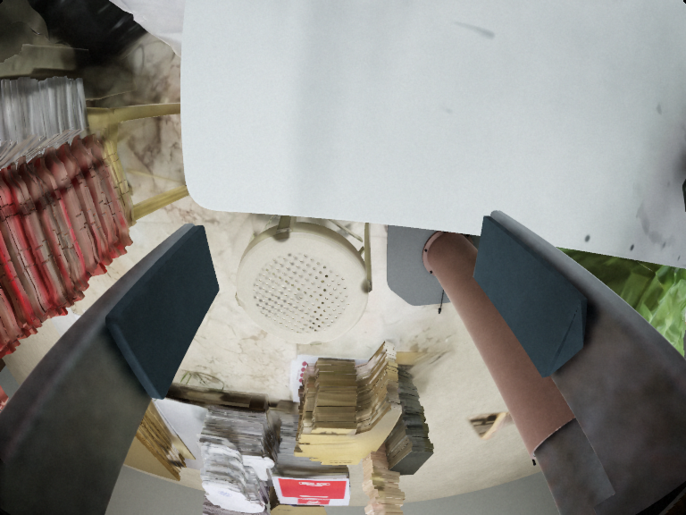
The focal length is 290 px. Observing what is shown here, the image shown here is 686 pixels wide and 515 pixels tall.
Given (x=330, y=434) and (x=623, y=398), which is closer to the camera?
(x=623, y=398)

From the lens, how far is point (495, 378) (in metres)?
0.553

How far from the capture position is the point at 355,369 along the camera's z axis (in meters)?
1.286

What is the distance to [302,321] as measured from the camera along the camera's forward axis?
68.6 cm

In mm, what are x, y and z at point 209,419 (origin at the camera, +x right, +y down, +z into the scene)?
(-695, 844, 1260)

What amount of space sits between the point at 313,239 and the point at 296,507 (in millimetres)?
1725

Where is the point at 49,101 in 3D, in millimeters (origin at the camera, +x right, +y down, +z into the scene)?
(-578, -307, 308)

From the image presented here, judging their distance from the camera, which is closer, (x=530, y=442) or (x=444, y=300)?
(x=530, y=442)

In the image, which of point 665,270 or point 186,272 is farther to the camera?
point 665,270

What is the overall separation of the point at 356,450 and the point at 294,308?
2.823 feet

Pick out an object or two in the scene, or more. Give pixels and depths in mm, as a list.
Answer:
- beige round stool (341, 260): 616 mm

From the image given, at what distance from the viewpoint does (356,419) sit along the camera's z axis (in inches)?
43.45

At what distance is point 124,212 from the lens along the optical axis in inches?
20.36

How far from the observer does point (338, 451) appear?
3.597 ft

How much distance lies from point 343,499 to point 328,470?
1.170 ft

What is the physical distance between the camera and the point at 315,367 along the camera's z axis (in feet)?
4.259

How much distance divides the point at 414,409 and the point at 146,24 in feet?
5.113

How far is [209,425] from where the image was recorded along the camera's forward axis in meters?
1.222
